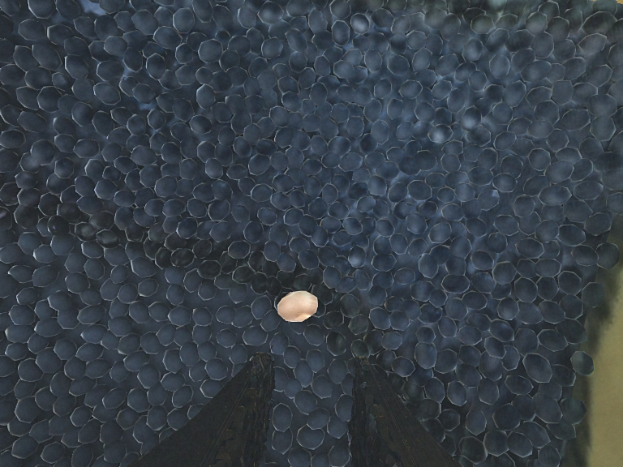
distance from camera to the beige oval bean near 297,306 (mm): 131
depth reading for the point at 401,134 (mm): 147
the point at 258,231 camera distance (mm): 145
